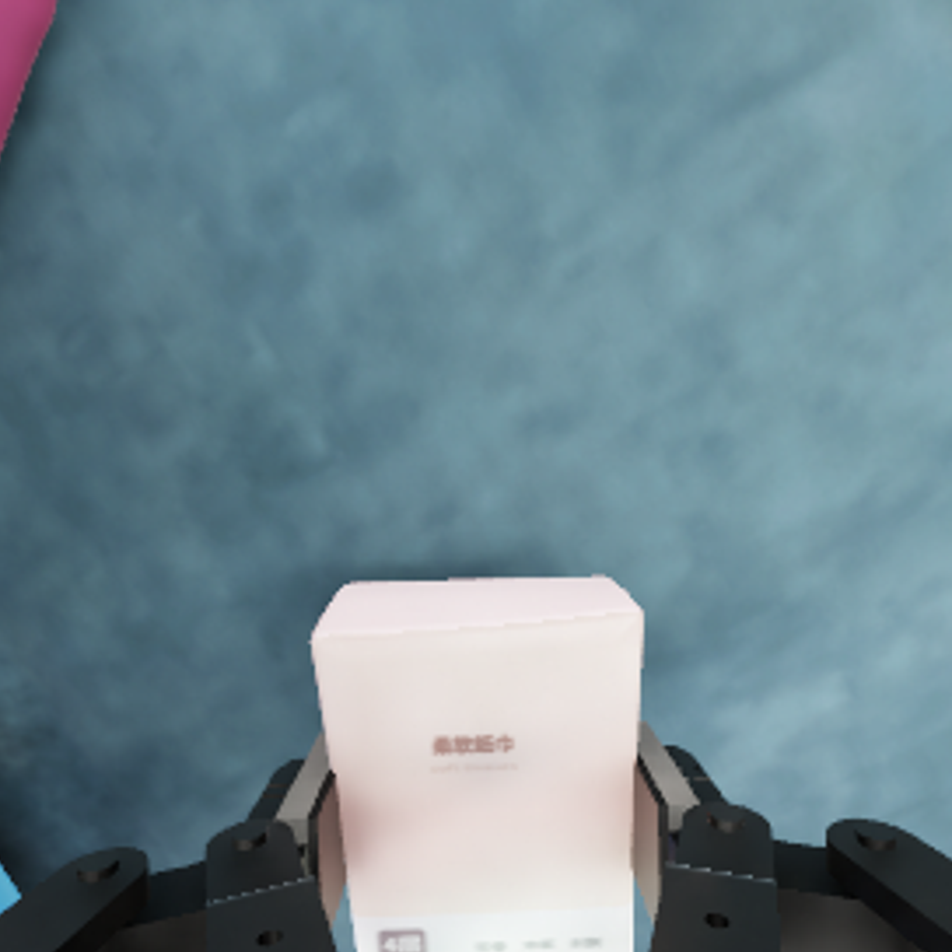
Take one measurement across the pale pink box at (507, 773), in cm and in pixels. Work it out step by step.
True size ≈ 5.2 cm
Opposite edges: (336, 778), (633, 770)
Size in the image = √((633 - 336)² + (778 - 770)²) = 297 px
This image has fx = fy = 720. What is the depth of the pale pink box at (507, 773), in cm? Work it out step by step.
Depth = focal length · true size / size in the image = 720 · 5.2 / 297 = 12.6 cm
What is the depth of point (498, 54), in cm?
13.9
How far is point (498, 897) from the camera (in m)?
0.132
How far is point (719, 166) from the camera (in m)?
0.145
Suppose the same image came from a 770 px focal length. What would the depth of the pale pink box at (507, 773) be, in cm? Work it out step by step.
Depth = focal length · true size / size in the image = 770 · 5.2 / 297 = 13.5 cm
